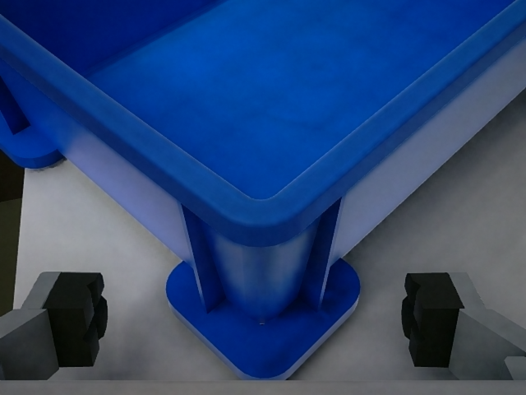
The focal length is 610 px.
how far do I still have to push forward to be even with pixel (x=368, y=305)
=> About 1.9 centimeters along the axis.
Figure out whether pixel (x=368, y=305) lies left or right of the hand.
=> It's right for pixel (x=368, y=305).
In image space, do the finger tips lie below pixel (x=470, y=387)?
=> No.
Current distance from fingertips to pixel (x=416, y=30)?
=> Something like 16.5 centimeters.
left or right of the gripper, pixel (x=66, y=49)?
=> That's left.
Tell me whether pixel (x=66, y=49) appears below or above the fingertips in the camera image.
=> Pixel (x=66, y=49) appears above the fingertips in the camera image.
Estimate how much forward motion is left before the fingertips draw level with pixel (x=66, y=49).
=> Approx. 11.0 centimeters.
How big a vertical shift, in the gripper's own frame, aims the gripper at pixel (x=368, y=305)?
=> About 2.0 centimeters down.
